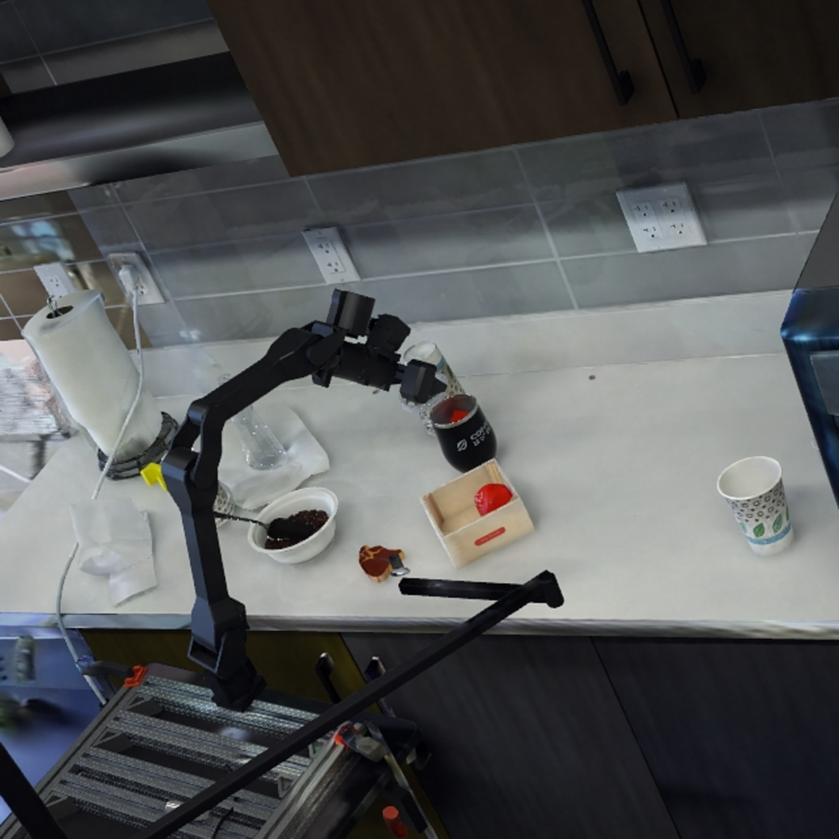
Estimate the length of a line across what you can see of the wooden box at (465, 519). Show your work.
True span ≈ 13.5 cm
Opposite edges: (436, 534), (517, 493)
Span in the image = sqrt((517 - 436)^2 + (534 - 493)^2) = 91 px
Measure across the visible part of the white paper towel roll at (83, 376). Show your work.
True span ≈ 15.7 cm
Opposite edges: (53, 392), (129, 355)
Span in the image = sqrt((129 - 53)^2 + (392 - 355)^2) = 85 px
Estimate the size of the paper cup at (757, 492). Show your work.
True span ≈ 13.5 cm
Opposite edges: (739, 460), (789, 546)
Span in the image = sqrt((789 - 739)^2 + (546 - 460)^2) = 99 px
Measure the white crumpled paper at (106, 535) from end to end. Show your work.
True span ≈ 12.5 cm
Opposite edges: (77, 540), (150, 530)
Span in the image = sqrt((150 - 77)^2 + (540 - 530)^2) = 74 px
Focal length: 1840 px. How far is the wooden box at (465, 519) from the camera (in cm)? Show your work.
Distance from the camera = focal length * true span / span in the image = 1840 * 13.5 / 91 = 273.0 cm
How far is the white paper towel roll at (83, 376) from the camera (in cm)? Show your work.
Distance from the camera = focal length * true span / span in the image = 1840 * 15.7 / 85 = 339.9 cm
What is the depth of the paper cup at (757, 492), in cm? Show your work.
Distance from the camera = focal length * true span / span in the image = 1840 * 13.5 / 99 = 250.9 cm
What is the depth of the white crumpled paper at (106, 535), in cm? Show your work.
Distance from the camera = focal length * true span / span in the image = 1840 * 12.5 / 74 = 310.8 cm
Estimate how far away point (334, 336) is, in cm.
271.0
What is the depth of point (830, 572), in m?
2.429
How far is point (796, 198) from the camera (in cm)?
270.3
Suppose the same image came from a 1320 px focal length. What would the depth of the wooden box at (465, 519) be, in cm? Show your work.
Distance from the camera = focal length * true span / span in the image = 1320 * 13.5 / 91 = 195.8 cm
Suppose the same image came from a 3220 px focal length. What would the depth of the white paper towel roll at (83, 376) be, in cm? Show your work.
Distance from the camera = focal length * true span / span in the image = 3220 * 15.7 / 85 = 594.8 cm
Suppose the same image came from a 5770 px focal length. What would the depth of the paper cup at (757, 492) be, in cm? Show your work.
Distance from the camera = focal length * true span / span in the image = 5770 * 13.5 / 99 = 786.8 cm
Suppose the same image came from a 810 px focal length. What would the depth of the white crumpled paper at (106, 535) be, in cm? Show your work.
Distance from the camera = focal length * true span / span in the image = 810 * 12.5 / 74 = 136.8 cm
